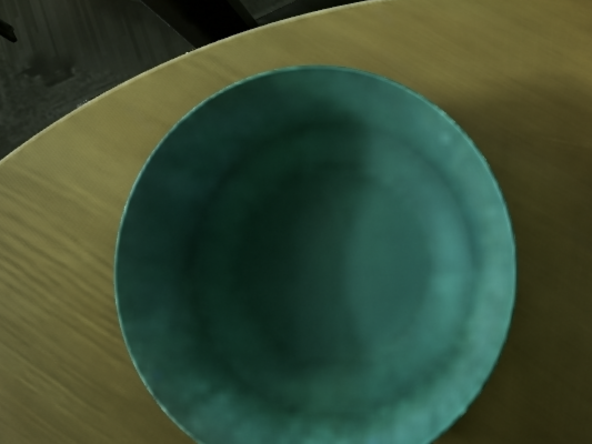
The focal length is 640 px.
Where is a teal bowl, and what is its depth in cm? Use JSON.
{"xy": [264, 264], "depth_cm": 32.8}
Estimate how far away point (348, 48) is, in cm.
34.6
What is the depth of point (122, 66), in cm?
119.1
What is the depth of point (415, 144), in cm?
30.8
